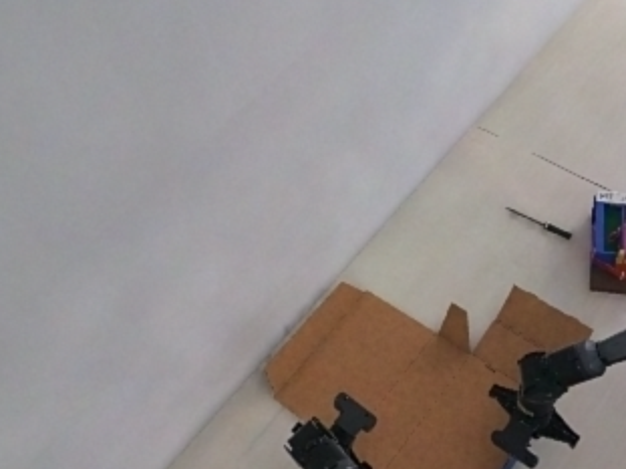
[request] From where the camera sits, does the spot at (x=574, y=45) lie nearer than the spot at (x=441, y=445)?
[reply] Nope
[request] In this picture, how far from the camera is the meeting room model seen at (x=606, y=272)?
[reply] Approximately 1.50 meters
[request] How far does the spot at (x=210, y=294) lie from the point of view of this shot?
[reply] Approximately 1.27 meters
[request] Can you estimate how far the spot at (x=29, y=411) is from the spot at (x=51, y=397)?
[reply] Approximately 0.03 meters
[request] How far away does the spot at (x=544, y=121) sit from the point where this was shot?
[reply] Approximately 1.78 meters
